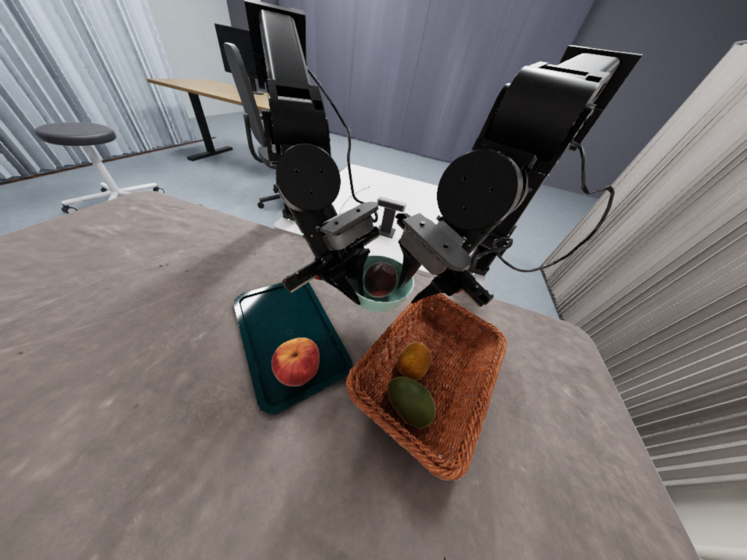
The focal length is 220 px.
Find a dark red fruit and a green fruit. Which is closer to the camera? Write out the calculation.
Dark red fruit: pixel (384, 284), depth ≈ 39.6 cm
Green fruit: pixel (409, 396), depth ≈ 34.5 cm
Depths: 34.5 < 39.6
Answer: green fruit
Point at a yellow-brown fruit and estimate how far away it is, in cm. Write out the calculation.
Location: (415, 364)
Opposite edges: (401, 352), (427, 369)
Size in the image = sqrt((427 - 401)^2 + (369 - 352)^2) = 31 px
True size ≈ 5.4 cm
Distance = focal length * true size / size in the image = 220 * 5.4 / 31 = 38.3 cm
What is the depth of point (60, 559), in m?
0.23
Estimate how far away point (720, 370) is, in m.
0.82
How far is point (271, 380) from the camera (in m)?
0.38
